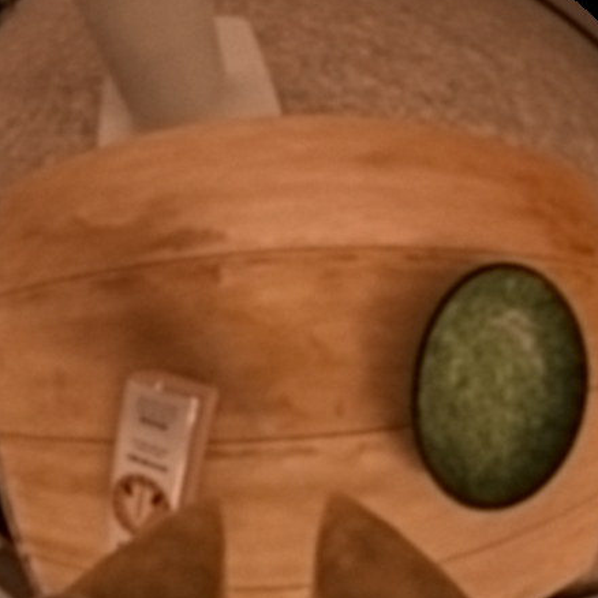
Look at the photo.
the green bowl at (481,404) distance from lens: 23.5 cm
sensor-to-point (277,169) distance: 27.1 cm
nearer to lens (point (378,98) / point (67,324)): Point (67,324)
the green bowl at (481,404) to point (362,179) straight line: 22.6 cm
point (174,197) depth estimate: 26.2 cm
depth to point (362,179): 27.4 cm
